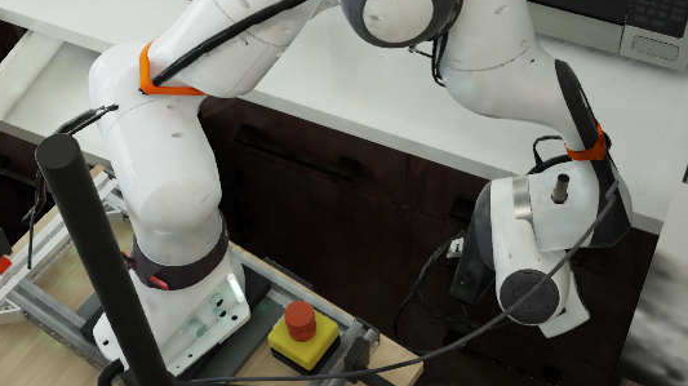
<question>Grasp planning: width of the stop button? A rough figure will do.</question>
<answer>I'd estimate 8 centimeters.</answer>
